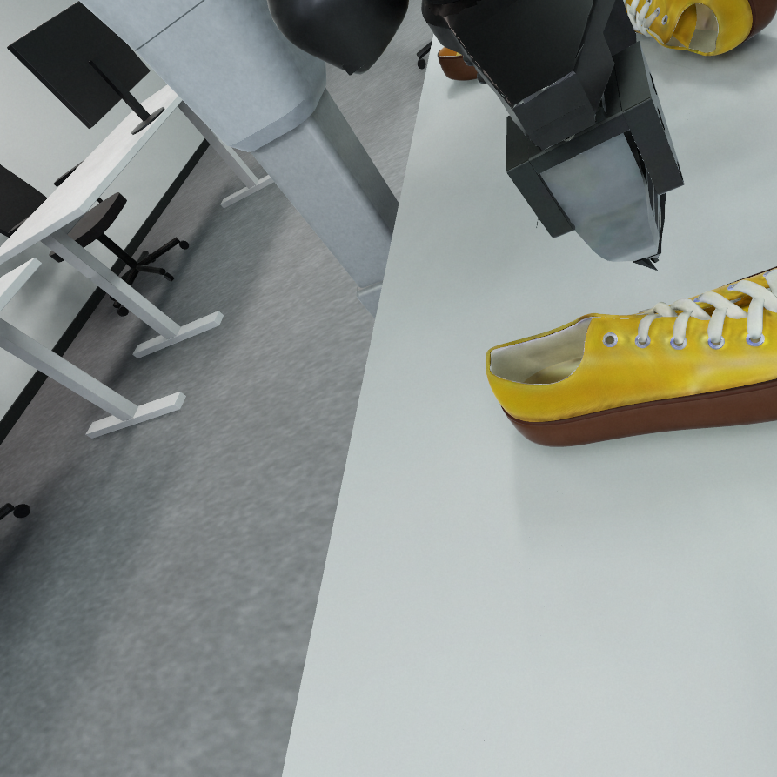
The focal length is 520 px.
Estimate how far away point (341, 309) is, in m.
2.074
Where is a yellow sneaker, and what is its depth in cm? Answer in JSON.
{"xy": [722, 372], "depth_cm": 27.0}
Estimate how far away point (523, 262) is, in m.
0.467
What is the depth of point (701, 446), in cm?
29.3
